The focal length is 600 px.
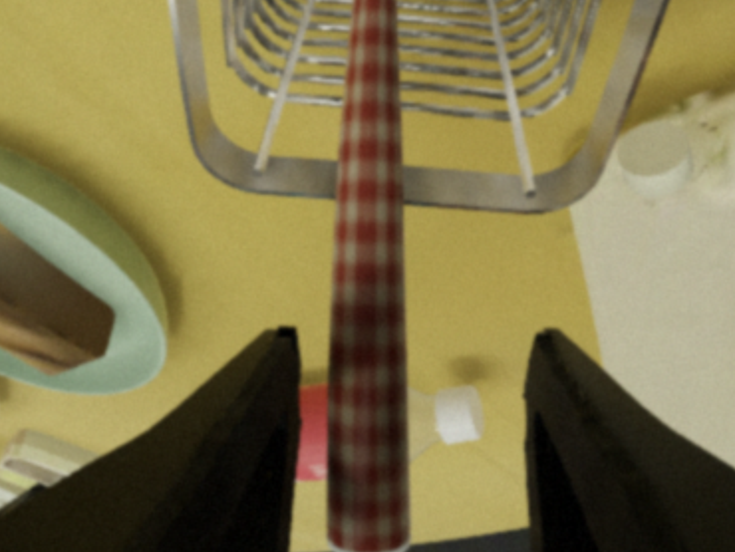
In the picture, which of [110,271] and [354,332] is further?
[110,271]

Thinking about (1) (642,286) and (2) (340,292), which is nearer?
(2) (340,292)

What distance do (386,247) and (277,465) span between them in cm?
3.8

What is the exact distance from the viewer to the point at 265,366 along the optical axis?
8.4 centimetres

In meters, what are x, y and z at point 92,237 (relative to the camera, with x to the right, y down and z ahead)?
(-0.116, -0.014, 0.234)

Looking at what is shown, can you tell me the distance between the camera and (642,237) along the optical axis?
0.164 m

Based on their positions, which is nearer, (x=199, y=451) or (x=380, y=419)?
(x=199, y=451)

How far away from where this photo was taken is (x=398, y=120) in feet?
0.301

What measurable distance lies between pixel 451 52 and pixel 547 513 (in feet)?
0.334

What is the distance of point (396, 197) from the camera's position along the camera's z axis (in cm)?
9.1

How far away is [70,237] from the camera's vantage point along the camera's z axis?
269 millimetres

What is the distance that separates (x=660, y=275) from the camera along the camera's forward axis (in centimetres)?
15.4

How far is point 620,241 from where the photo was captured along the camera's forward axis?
0.553ft

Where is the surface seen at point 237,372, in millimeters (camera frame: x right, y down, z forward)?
(-18, 13, 81)

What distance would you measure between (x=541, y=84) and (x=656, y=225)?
0.071 m

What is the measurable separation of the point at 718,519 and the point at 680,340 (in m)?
0.109

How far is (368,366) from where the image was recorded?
0.090 meters
